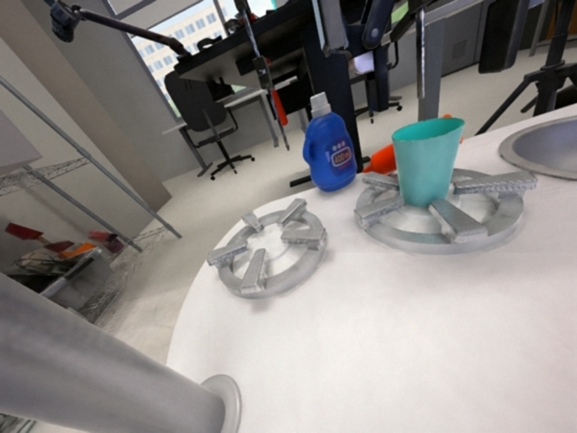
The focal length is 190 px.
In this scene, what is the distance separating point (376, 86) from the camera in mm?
131

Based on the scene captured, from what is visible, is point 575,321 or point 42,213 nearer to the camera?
point 575,321

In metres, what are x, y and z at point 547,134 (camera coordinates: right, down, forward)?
(0.324, -0.103, 0.236)

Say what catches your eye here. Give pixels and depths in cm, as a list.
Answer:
- blue detergent bottle (324,134): 24.3 cm
- teal cup (421,149): 14.8 cm

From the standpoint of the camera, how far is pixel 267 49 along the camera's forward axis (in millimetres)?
402

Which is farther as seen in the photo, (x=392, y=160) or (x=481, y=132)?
(x=481, y=132)

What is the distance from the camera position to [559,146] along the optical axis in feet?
0.778

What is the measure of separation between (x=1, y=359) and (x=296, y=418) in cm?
12.1

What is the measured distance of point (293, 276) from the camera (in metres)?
0.169

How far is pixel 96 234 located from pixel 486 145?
5.660ft

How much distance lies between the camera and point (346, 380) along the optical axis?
0.359 ft

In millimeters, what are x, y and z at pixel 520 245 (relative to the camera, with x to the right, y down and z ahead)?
(166, 21, 136)

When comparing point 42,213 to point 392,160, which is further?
point 42,213

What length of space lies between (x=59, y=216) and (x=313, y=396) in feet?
6.354

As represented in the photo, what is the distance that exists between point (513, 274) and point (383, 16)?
178 millimetres

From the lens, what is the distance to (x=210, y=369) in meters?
0.140

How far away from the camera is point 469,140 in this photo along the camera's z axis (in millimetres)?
273

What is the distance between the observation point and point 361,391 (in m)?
0.104
